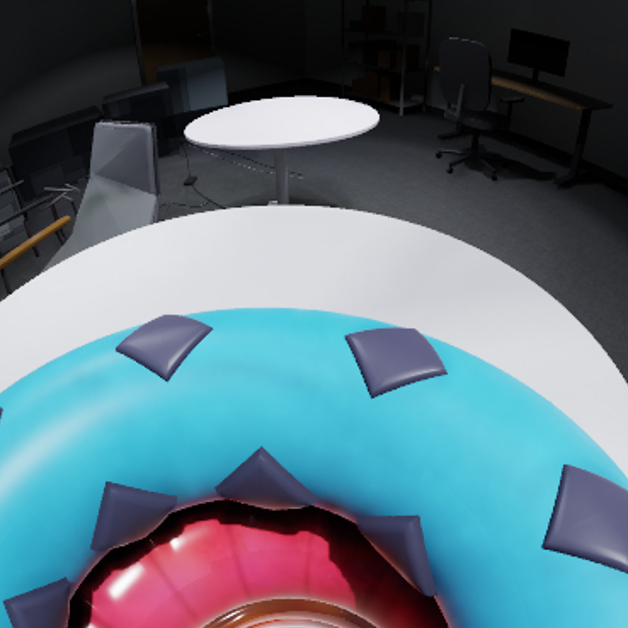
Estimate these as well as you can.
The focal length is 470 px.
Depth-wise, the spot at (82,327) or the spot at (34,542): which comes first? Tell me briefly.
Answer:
Should be the spot at (34,542).
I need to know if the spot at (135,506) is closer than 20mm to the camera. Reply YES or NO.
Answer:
NO
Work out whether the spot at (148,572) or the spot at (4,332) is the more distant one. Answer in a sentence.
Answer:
The more distant is the spot at (4,332).
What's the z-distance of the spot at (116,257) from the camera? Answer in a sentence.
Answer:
The camera is 696mm from the spot at (116,257).
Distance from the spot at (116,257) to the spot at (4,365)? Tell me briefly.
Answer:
Best guess: 247mm.
